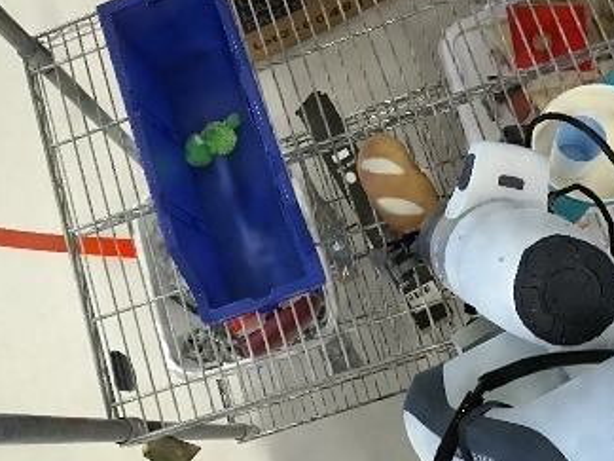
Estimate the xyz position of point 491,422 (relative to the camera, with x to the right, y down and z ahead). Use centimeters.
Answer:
(10.7, 11.2, 46.5)

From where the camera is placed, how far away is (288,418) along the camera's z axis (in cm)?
157.2

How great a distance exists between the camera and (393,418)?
154.4cm

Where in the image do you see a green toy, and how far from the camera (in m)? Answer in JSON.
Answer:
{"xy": [218, 145], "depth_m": 0.921}

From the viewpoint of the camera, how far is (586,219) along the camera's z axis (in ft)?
4.04

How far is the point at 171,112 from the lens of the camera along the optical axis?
3.185 ft

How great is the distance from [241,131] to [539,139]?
1.104 feet

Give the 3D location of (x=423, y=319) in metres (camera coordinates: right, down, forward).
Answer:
(0.194, 0.150, 1.343)

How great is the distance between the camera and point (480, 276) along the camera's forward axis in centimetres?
55.6

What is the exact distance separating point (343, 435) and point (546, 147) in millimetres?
836

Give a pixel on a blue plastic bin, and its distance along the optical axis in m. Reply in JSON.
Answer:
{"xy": [247, 198], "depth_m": 0.933}

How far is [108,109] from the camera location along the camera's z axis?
1.80m

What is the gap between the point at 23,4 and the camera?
6.243ft

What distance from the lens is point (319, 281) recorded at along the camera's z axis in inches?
32.32

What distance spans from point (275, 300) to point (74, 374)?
975 mm

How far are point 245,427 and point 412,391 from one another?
90.7cm
